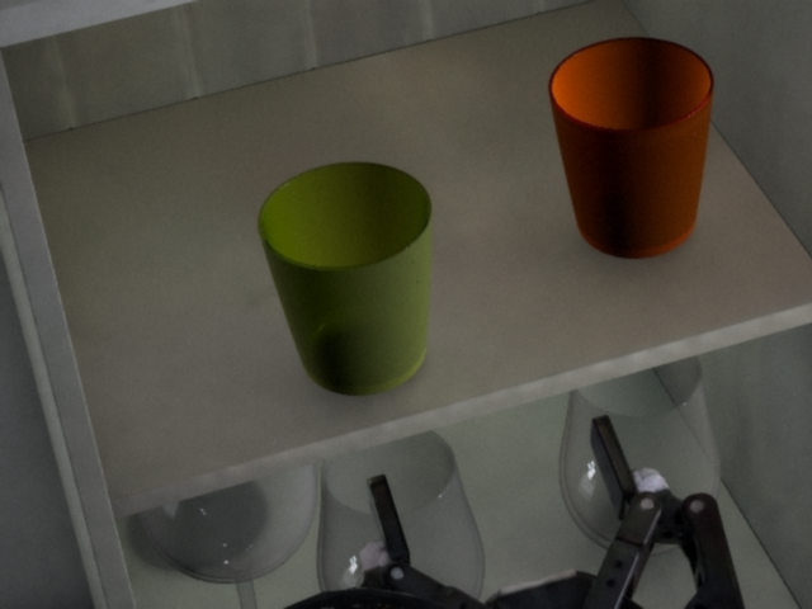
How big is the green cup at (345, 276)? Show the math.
Real span ≈ 10.4 cm
Opposite edges: (345, 162), (345, 394)
Apparent span = 394 - 162 = 232 px
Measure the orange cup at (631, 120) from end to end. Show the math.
Real span ≈ 10.5 cm
Opposite edges: (631, 37), (631, 258)
Apparent span = 258 - 37 = 221 px
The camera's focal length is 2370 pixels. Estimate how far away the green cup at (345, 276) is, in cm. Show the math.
Depth = focal length * real span / apparent span = 2370 * 10.4 / 232 = 106.2 cm
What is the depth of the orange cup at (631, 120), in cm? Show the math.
Depth = focal length * real span / apparent span = 2370 * 10.5 / 221 = 112.6 cm
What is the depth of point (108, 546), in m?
1.04
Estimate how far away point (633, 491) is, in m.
0.91
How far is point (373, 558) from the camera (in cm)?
89.6
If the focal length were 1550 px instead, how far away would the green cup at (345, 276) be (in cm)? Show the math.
Depth = focal length * real span / apparent span = 1550 * 10.4 / 232 = 69.5 cm
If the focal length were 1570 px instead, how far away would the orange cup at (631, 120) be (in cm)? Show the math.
Depth = focal length * real span / apparent span = 1570 * 10.5 / 221 = 74.6 cm
